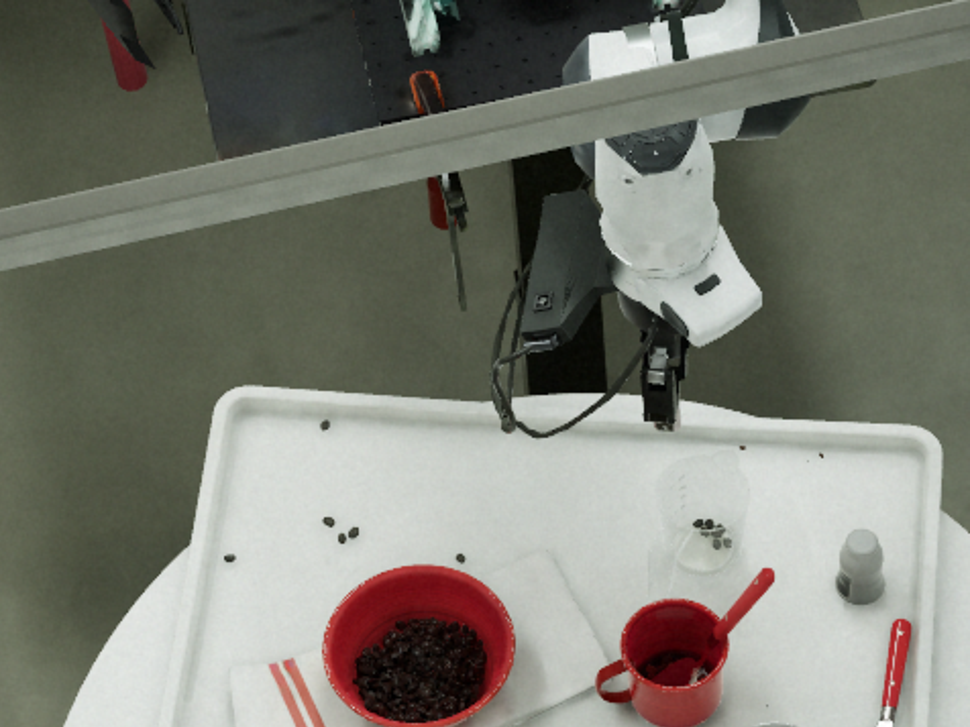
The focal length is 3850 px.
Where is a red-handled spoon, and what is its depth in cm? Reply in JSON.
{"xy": [681, 677], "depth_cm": 326.3}
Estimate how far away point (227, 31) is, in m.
3.512
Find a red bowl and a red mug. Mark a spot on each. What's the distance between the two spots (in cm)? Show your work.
Red bowl: pixel (433, 591), depth ~ 331.4 cm
Red mug: pixel (699, 699), depth ~ 322.1 cm
Difference across the image ~ 23.7 cm
Depth difference = 331.4 - 322.1 = 9.3 cm
Straight-line distance = sqrt(difference across the image**2 + depth difference**2) = sqrt(23.7**2 + 9.3**2) = 25.5 cm
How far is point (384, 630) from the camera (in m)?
3.328
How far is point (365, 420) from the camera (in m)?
3.463
